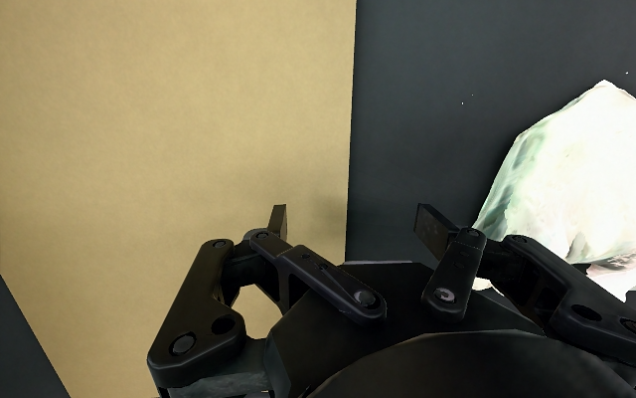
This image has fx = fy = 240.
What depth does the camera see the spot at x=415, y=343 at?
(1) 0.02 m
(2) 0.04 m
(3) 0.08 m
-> (2)
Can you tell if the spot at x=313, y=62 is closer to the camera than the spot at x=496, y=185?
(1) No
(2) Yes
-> (2)
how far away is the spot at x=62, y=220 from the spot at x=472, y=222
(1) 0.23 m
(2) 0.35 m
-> (2)
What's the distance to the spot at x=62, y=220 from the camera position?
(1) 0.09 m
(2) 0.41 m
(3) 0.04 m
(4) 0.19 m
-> (4)
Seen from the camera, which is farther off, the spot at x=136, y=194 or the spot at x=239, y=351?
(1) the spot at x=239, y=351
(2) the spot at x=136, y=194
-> (2)
